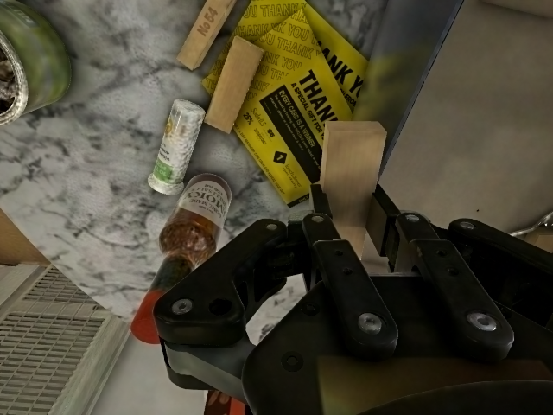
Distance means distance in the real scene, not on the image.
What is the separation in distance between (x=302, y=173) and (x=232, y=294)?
247 mm

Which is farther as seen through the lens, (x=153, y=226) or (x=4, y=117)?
(x=153, y=226)

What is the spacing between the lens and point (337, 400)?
62mm

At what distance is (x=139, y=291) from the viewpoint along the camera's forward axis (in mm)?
435

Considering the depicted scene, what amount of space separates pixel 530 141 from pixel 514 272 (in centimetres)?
26.7

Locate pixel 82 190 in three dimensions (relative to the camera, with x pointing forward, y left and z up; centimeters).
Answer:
(35.0, 21.7, 1.9)

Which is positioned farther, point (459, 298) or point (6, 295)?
point (6, 295)

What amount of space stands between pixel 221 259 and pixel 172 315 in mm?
25

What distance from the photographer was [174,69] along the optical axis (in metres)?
0.28

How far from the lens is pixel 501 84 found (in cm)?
27.0

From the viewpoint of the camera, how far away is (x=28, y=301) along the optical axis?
1.11m

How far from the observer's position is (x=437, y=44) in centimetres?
15.4

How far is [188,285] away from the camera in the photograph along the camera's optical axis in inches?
3.51

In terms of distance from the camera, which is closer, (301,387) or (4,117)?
(301,387)

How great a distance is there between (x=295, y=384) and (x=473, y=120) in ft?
1.01

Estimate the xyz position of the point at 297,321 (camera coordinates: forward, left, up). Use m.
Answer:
(0.080, -0.005, -0.029)

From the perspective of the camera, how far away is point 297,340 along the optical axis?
2.95 inches
